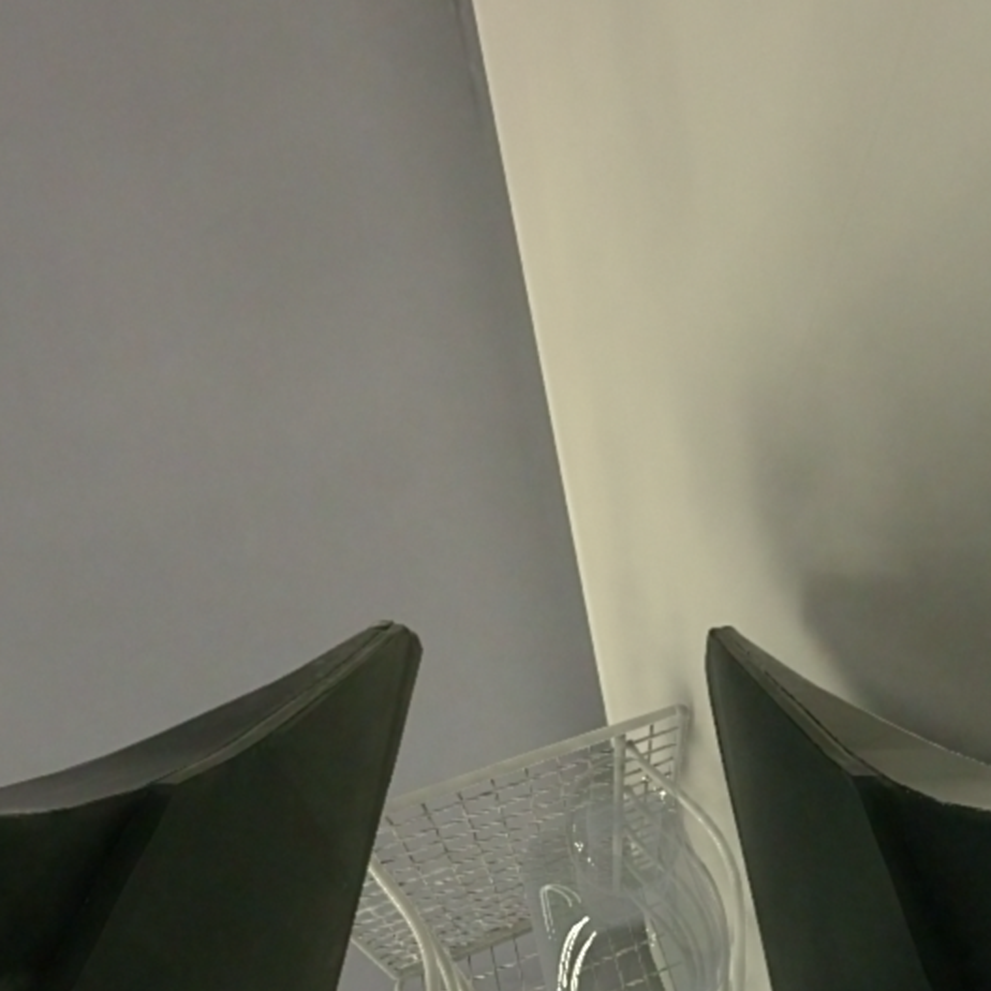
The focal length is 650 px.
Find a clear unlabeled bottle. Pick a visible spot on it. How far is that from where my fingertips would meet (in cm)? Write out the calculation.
Where the fingertips would meet: at (555, 615), depth ≈ 13.5 cm
Clear unlabeled bottle: at (615, 885), depth ≈ 15.0 cm
Forward = object depth − fingertip depth = 15.0 − 13.5 = 1.5 cm
Right of the fingertips ≈ 1.3 cm
Down from the fingertips ≈ 6.6 cm
Distance = √(forward² + right² + down²) = √(1.5² + 1.3² + 6.6²) = 6.9 cm
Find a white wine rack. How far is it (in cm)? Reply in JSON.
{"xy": [414, 922], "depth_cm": 20.1}
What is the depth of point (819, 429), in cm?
12.3
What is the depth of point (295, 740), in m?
0.09
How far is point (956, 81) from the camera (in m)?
0.08
